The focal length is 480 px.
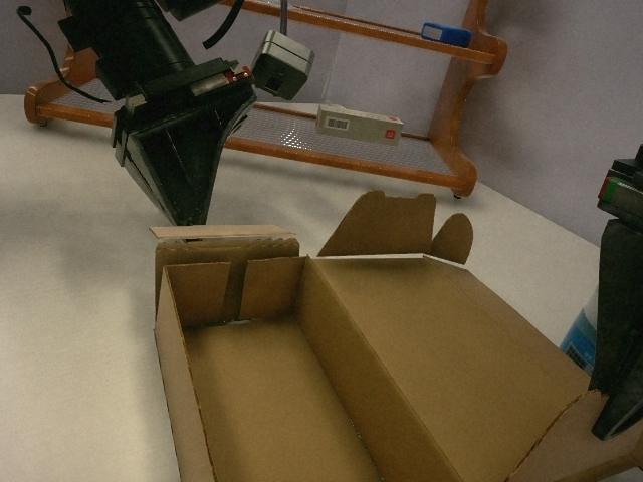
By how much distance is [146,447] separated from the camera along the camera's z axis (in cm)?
22.5

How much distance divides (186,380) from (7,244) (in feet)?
0.690

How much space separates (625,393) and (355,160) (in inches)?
16.14

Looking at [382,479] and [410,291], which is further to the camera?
[410,291]

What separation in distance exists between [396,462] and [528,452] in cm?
7.1

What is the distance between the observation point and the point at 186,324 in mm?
293

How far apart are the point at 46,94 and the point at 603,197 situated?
1.757 feet

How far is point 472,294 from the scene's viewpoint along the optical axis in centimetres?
31.7

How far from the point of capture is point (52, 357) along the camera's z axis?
0.257 m

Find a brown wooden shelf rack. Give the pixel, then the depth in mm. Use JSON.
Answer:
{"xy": [308, 146], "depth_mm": 570}

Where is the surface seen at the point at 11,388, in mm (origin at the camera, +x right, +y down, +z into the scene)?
(-153, 73, 237)

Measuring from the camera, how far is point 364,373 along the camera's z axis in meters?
0.244

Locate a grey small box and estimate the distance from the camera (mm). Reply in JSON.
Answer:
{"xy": [366, 131], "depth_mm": 625}

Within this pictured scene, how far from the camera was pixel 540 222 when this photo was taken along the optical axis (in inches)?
22.78

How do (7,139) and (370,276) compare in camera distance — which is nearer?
(370,276)

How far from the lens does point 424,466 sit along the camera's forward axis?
0.664ft

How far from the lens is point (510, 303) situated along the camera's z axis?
40.3cm

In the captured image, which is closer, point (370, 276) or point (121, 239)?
point (370, 276)

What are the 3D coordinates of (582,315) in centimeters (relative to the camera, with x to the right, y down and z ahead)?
(16.7, 4.8, 30.9)
